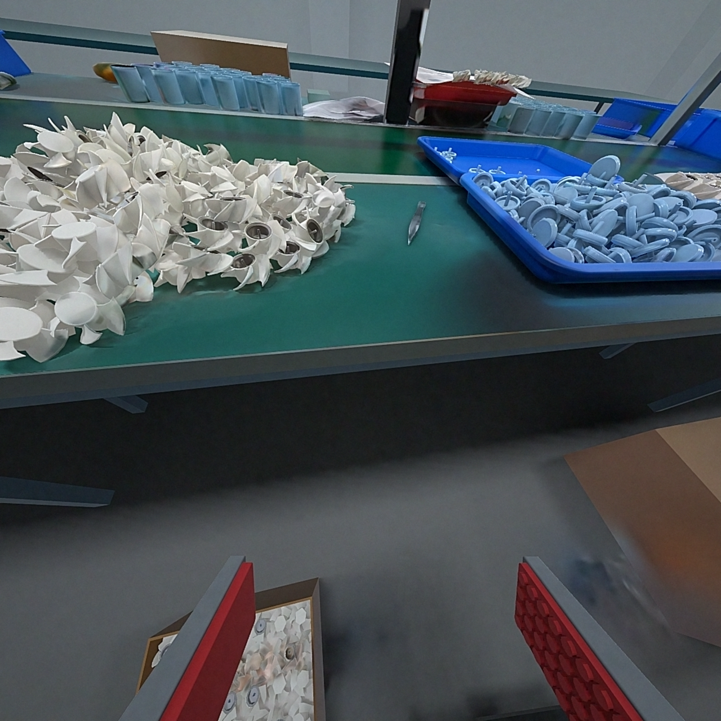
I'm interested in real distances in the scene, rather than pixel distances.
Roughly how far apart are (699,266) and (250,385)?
1118mm

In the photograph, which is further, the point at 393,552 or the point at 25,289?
the point at 393,552

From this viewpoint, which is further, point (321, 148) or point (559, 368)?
point (559, 368)

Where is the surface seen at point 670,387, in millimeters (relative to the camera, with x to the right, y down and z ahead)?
(1545, 136, 1132)

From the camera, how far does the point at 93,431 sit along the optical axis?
0.811 meters

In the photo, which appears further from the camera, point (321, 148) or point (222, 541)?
point (222, 541)

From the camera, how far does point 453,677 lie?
21.97 inches

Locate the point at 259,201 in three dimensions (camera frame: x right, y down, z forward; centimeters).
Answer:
(-10.5, -16.5, 23.6)

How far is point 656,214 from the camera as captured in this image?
0.857 feet

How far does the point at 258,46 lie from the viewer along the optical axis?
0.737 meters

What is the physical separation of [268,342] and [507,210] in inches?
13.46

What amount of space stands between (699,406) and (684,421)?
0.170m

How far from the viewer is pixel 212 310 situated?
193 millimetres

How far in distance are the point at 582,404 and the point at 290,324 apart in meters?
1.384

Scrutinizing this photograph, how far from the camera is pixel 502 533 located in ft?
2.406

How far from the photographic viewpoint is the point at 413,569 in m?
0.667

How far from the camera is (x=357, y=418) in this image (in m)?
0.916

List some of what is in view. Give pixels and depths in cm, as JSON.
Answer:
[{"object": "rotor", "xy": [325, 201], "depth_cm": 23.2}, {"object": "blue tray", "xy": [676, 271], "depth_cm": 23.3}, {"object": "long flat strip", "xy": [418, 179], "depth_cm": 41.3}]
